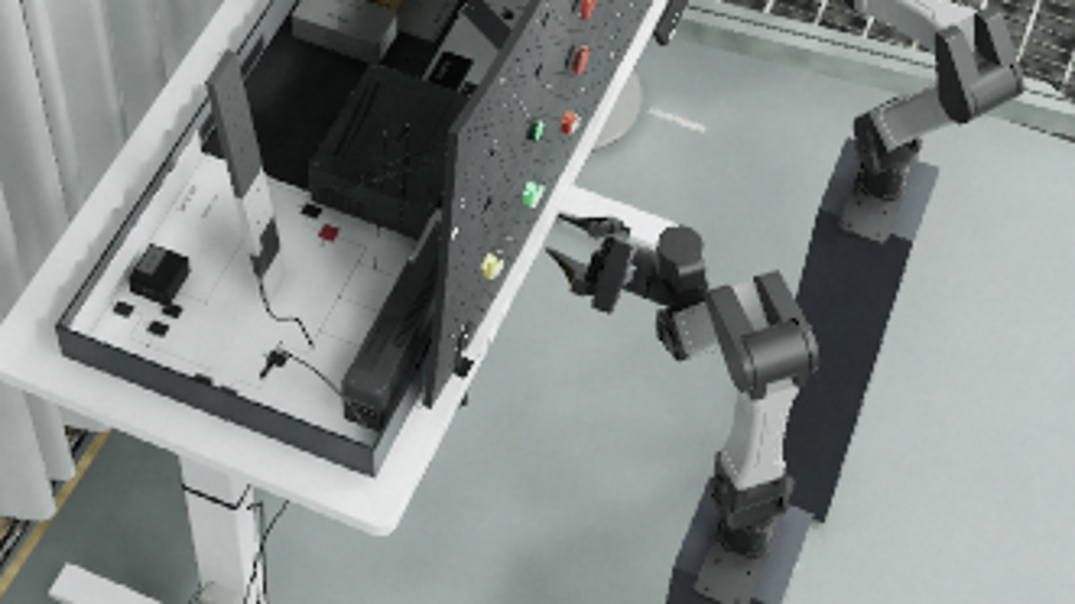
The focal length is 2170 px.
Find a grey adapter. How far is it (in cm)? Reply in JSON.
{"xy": [313, 24], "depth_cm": 316.4}
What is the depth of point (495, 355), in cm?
386.8
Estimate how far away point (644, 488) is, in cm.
371.2
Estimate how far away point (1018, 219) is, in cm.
409.0
